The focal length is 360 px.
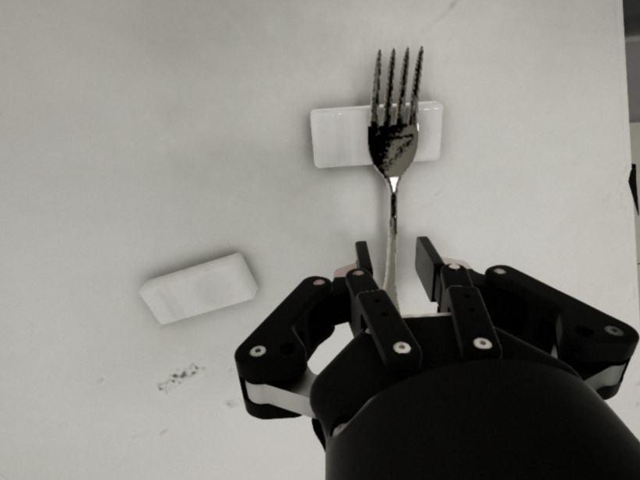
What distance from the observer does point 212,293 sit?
23.9 cm

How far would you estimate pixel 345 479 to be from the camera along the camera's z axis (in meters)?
0.072

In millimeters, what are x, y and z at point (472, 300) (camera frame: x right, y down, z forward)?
(57, 23, 130)

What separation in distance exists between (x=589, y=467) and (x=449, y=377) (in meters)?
0.026

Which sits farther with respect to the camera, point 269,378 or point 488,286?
point 488,286

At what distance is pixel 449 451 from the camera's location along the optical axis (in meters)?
0.060

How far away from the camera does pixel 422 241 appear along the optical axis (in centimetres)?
19.4

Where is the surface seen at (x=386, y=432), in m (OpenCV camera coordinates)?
(0.013, 0.039, 0.070)

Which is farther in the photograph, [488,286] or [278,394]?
[488,286]

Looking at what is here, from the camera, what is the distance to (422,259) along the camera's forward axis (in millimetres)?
192

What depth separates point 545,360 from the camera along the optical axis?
0.108m

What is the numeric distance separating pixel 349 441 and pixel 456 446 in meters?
0.026

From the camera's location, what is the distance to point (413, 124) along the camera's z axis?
18.7 centimetres

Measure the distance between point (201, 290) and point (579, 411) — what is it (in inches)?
8.43

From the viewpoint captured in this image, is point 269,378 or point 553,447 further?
point 269,378

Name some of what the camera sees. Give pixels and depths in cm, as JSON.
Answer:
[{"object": "silver fork", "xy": [399, 137], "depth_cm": 19.1}]

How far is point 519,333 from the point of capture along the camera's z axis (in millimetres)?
149
